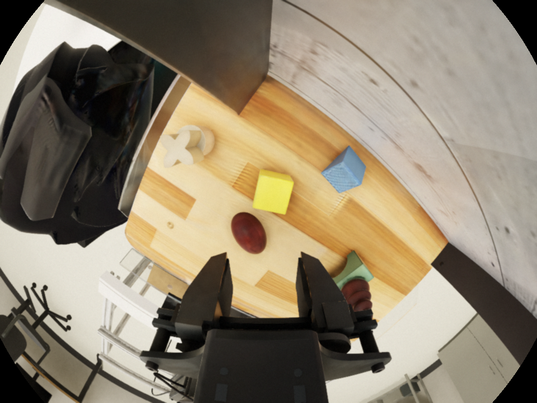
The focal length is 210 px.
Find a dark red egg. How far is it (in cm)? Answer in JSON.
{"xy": [250, 232], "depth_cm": 19.7}
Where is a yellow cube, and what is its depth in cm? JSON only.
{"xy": [269, 186], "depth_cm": 16.8}
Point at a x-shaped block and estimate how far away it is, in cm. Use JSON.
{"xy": [176, 155], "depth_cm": 13.3}
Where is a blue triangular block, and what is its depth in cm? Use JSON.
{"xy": [342, 167], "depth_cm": 17.4}
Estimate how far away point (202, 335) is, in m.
0.065
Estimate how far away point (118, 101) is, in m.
0.208
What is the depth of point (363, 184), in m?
0.197
